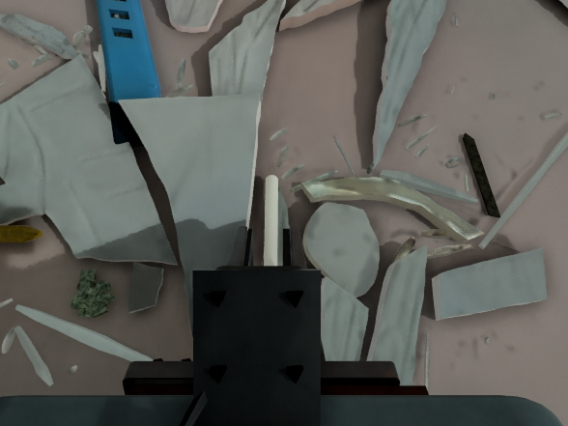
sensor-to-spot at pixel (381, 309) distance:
22.6 centimeters
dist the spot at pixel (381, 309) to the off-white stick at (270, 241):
6.6 centimeters
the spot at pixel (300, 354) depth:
9.5 centimeters
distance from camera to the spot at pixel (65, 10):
29.6 centimeters
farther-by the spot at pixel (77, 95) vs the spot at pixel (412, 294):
3.5 centimeters
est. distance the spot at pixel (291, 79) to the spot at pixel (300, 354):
21.6 centimeters
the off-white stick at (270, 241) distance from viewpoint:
23.1 centimeters
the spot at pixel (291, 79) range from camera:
27.9 centimeters
